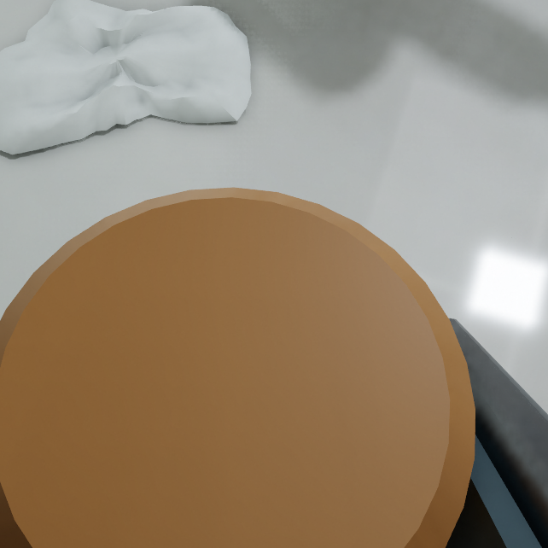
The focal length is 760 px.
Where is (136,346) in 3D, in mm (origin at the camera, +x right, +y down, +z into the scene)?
(-8, 4, 44)

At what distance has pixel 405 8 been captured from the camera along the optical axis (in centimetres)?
41.8

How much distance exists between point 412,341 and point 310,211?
1.1cm

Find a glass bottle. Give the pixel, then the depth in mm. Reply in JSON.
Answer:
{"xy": [285, 393], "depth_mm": 43}

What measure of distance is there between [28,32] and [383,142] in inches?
7.66

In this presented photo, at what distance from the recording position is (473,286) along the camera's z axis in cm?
35.0

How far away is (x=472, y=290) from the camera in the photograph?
0.35m

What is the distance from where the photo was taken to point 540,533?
0.145 feet

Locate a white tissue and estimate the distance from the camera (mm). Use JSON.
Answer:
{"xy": [206, 66], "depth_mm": 388}

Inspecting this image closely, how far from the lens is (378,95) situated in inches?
15.52

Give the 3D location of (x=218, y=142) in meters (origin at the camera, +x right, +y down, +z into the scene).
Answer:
(-0.027, -0.065, 0.380)

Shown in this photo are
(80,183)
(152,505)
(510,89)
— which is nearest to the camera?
(152,505)

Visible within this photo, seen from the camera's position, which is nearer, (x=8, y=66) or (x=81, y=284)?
(x=81, y=284)

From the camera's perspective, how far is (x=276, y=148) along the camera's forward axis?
1.246 ft

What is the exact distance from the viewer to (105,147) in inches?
14.89

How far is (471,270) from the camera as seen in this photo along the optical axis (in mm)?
354

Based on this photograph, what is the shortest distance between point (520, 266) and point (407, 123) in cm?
9.3

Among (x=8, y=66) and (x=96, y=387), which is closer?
(x=96, y=387)
